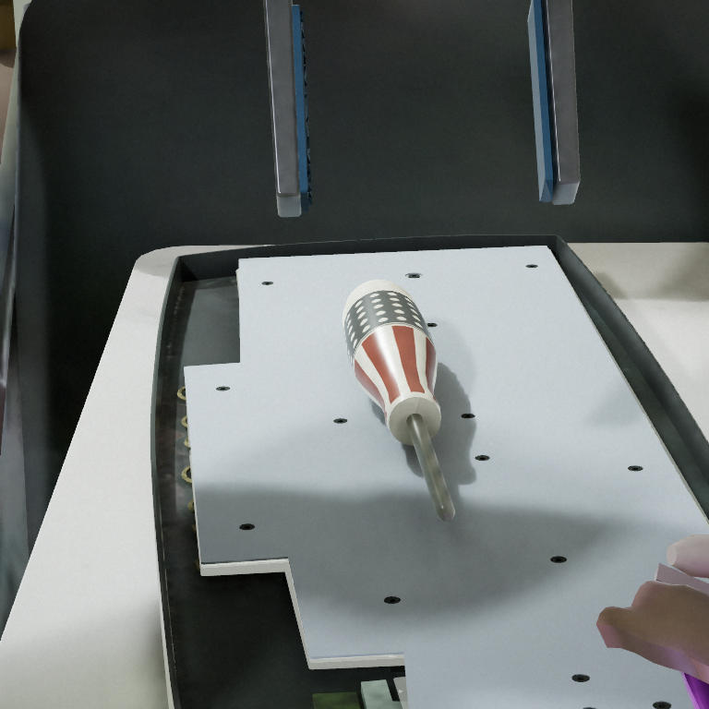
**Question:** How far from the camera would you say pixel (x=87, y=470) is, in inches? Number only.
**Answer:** 34.9

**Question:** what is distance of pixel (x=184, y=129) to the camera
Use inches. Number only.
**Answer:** 45.5

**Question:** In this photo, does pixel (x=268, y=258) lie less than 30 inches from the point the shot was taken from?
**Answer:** nope

